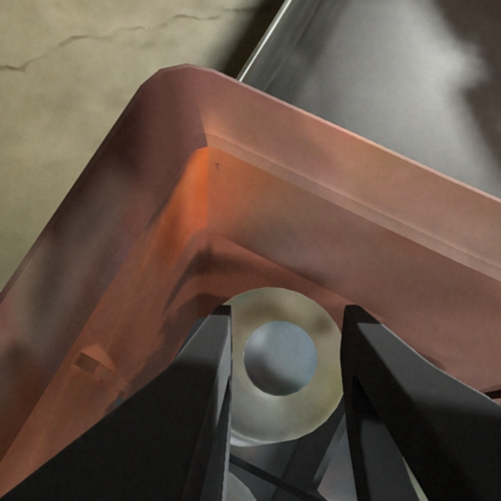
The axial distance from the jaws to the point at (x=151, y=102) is 13 millimetres.
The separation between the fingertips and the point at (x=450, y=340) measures 39 millimetres.
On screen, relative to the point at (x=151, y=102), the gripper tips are lower.
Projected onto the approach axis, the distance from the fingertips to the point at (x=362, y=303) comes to 15 millimetres.
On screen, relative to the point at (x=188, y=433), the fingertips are higher.
